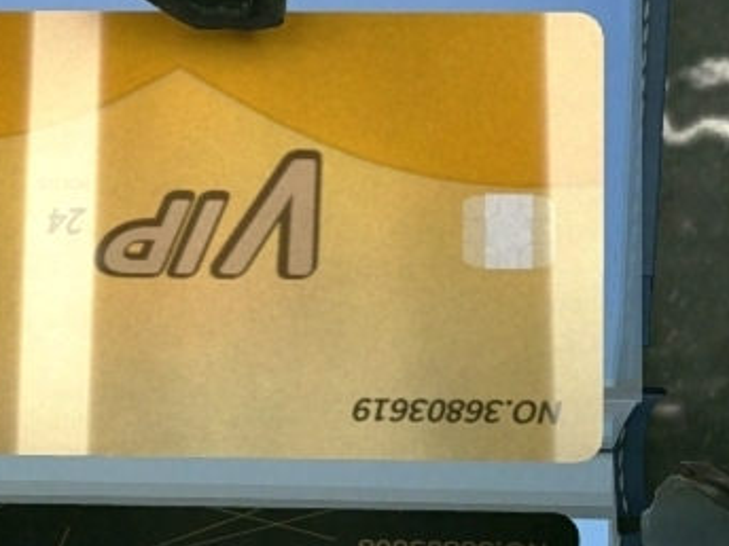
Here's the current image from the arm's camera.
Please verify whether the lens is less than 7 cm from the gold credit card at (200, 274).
Nope.

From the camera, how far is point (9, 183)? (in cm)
I'd say 16.0 cm.

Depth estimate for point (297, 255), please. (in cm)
Estimated at 16.3 cm.

